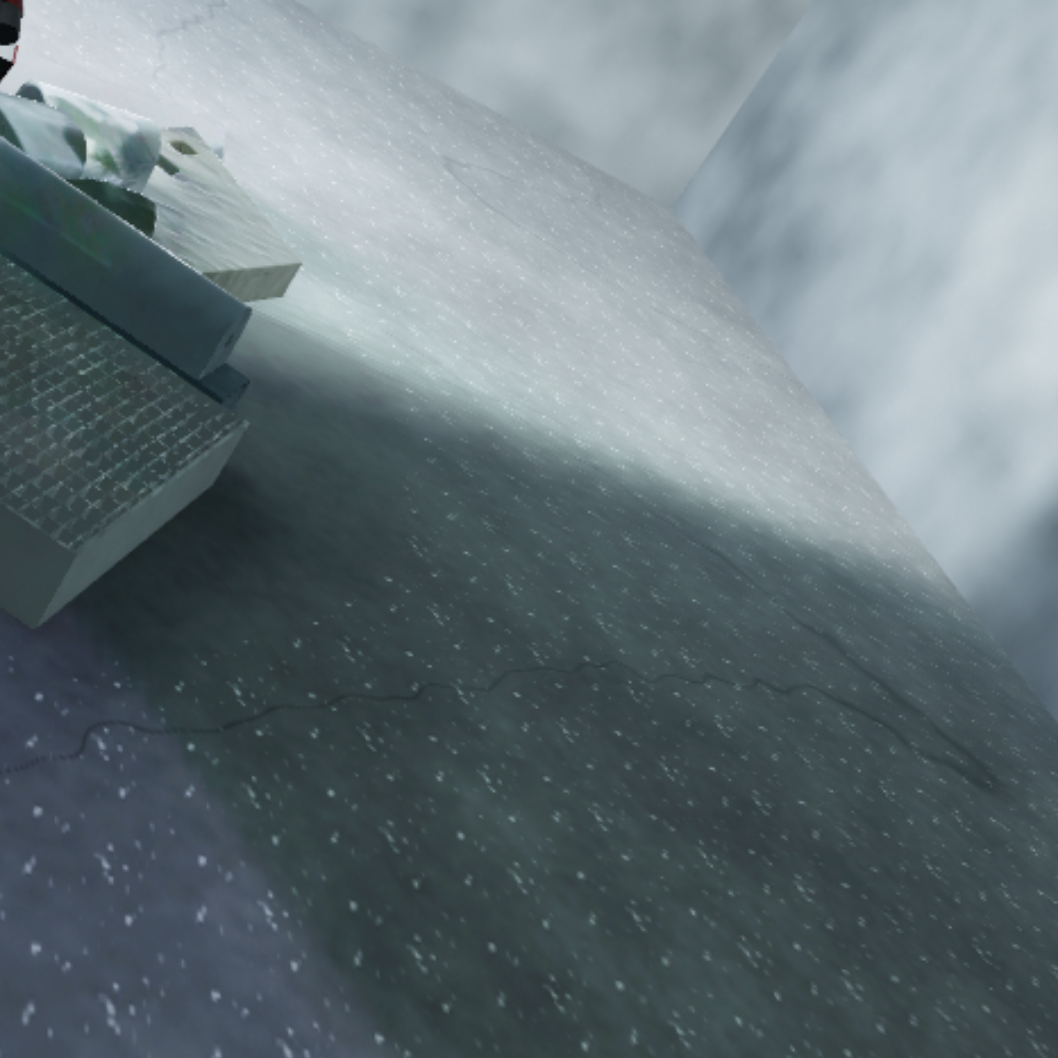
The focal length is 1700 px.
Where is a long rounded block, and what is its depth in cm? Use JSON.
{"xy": [112, 275], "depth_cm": 334.5}
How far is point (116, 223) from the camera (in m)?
3.372
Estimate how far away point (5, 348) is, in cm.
309.4
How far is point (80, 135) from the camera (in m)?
3.845
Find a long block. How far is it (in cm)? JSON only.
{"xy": [230, 387], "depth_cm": 343.4}
